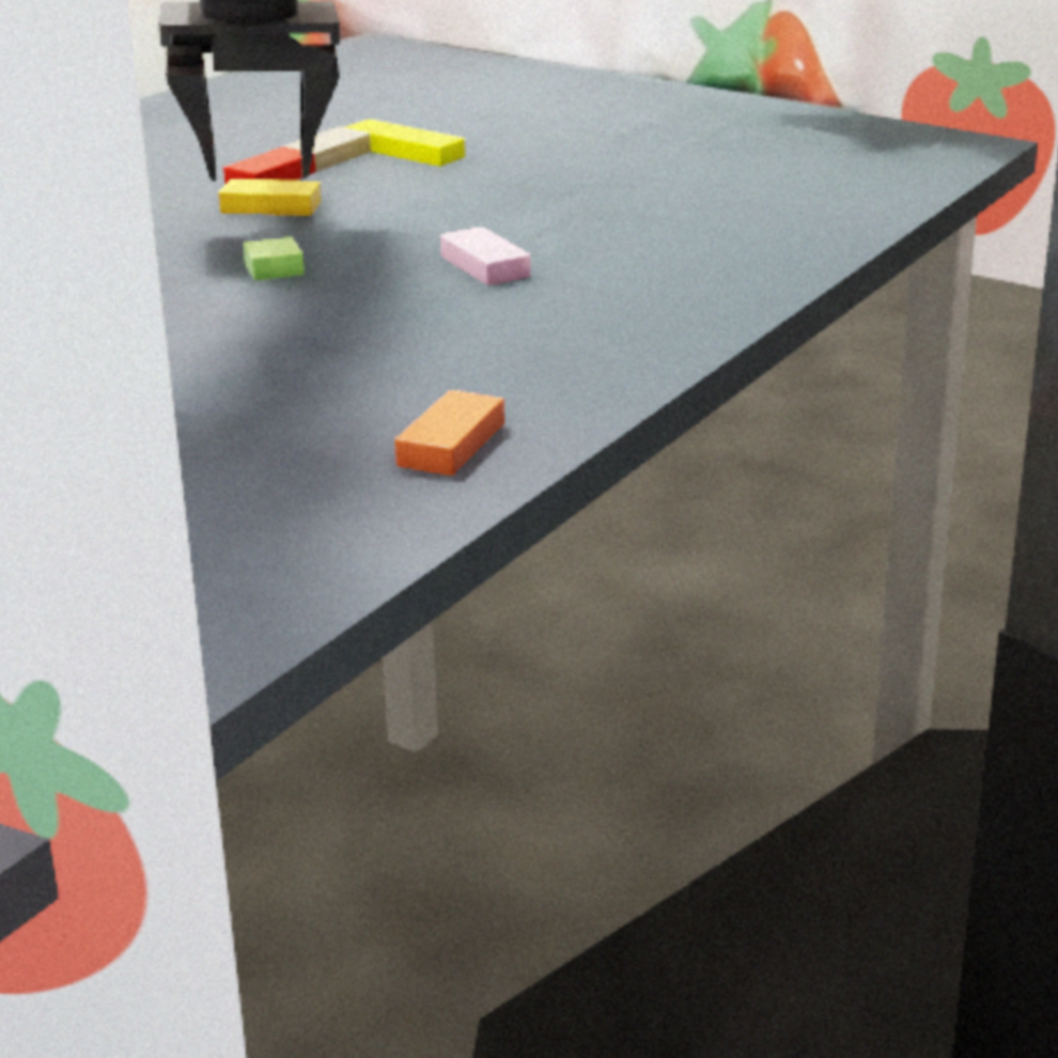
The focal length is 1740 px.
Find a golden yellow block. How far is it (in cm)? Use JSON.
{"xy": [278, 203], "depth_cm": 115.3}
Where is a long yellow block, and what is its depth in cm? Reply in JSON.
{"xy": [382, 143], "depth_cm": 128.5}
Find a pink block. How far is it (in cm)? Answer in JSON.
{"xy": [499, 262], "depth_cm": 104.5}
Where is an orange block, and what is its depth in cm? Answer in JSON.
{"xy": [455, 411], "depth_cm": 84.8}
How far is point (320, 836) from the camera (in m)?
1.721
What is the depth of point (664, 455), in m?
2.511
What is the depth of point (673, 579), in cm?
219.2
